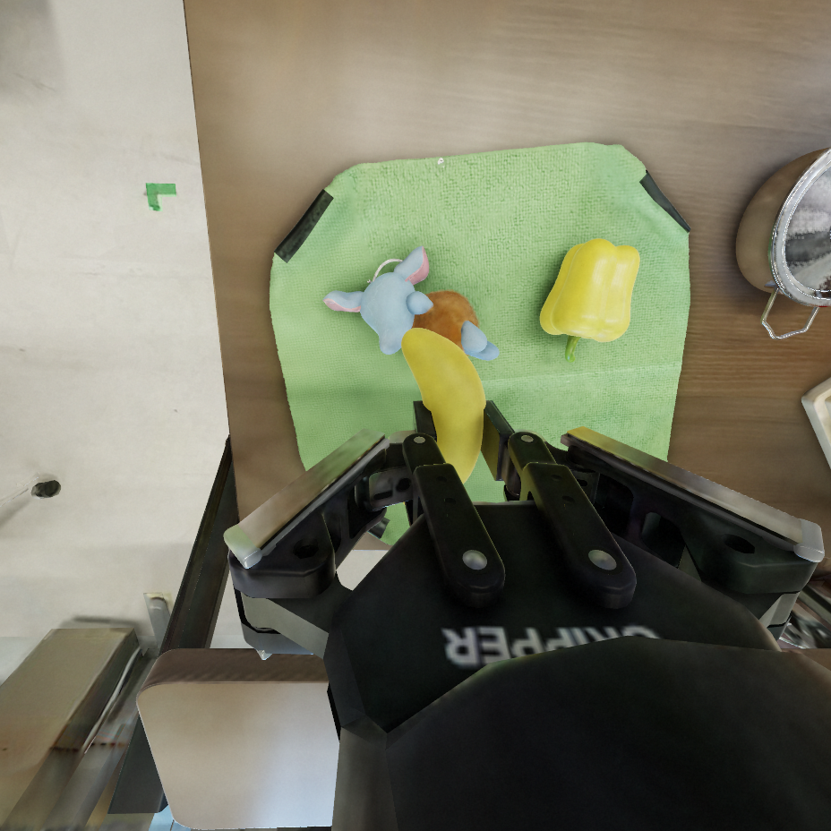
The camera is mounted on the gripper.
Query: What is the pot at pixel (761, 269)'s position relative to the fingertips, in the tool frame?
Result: Right 21.0 centimeters, then up 7.0 centimeters, then forward 7.4 centimeters.
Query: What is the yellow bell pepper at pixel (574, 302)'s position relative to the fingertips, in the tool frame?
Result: Right 7.7 centimeters, then up 5.2 centimeters, then forward 4.7 centimeters.
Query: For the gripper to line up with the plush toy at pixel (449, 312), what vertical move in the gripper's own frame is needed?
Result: Up 4.6 centimeters.
